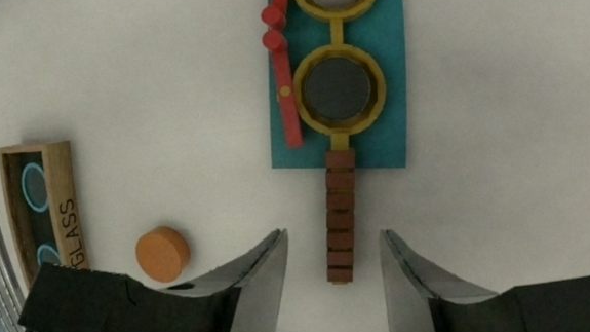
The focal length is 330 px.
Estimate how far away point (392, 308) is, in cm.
11.2
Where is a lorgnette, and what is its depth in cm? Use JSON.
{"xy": [270, 14], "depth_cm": 14.1}
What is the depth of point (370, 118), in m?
0.16
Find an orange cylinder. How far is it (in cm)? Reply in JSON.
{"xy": [159, 249], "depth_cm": 19.3}
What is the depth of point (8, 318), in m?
0.27
